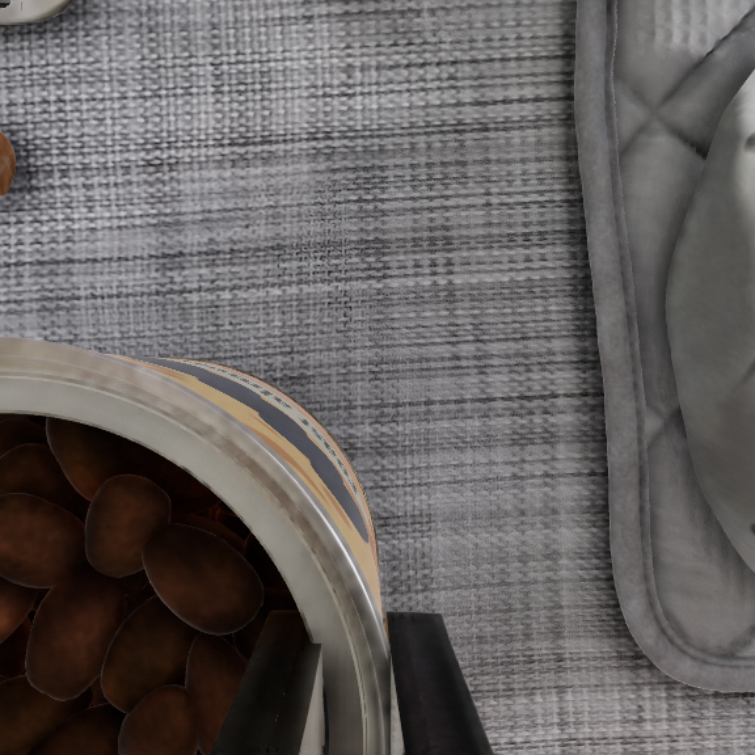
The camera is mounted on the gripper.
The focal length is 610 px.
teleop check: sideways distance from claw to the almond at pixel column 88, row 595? 3.9 centimetres left
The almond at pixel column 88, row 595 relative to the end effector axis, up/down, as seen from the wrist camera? 0.6 centimetres up
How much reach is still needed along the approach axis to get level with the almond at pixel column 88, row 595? 1.5 centimetres
